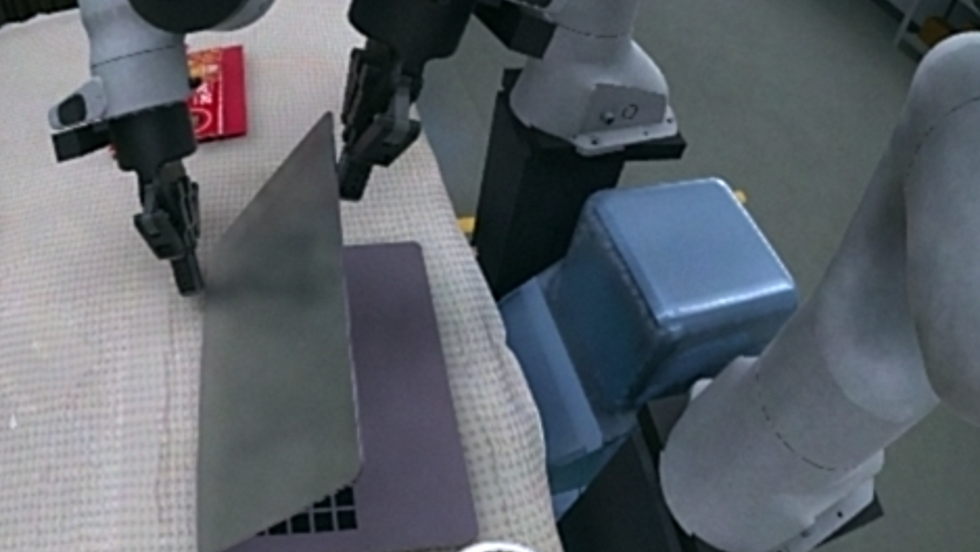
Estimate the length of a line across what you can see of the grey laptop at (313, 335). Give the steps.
Actual size ≈ 21.0 cm
Edge pixels: (200, 346), (436, 324)
Size in pixels = √((436 - 200)² + (346 - 324)²) = 237 px
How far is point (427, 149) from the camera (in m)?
0.742
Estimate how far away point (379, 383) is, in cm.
52.1
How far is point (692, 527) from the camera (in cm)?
42.7
